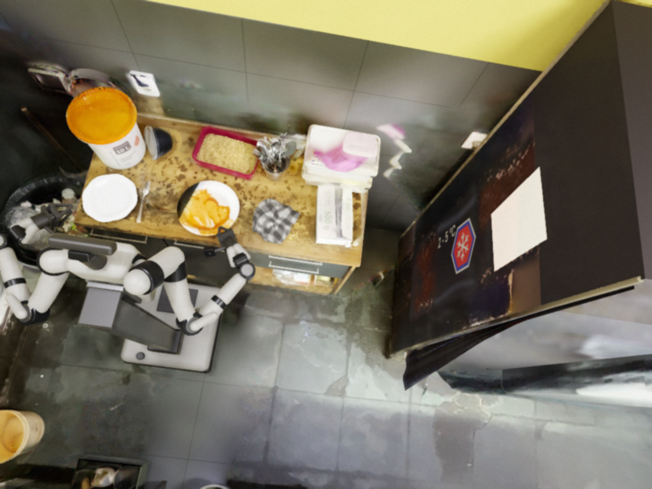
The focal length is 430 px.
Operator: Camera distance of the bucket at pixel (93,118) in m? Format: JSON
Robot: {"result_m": 1.66}
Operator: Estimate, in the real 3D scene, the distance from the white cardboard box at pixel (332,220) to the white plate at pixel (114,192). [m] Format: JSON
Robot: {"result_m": 0.94}
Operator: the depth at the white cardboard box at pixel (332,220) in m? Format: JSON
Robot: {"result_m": 1.88}
